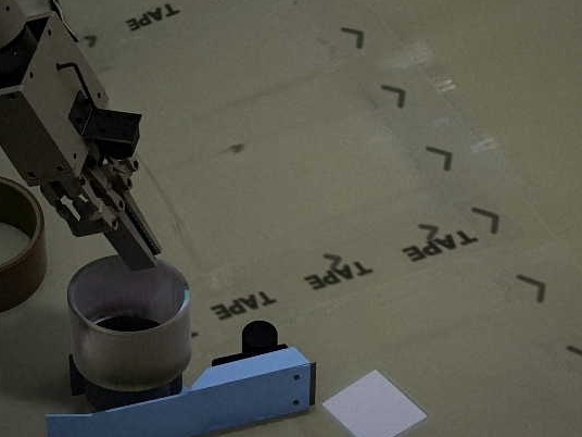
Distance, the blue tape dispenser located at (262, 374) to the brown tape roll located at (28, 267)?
Approximately 0.21 m.
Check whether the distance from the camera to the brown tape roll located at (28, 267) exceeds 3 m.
No.
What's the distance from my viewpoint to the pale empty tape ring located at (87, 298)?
Approximately 2.01 m.
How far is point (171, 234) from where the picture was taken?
Approximately 2.19 m.
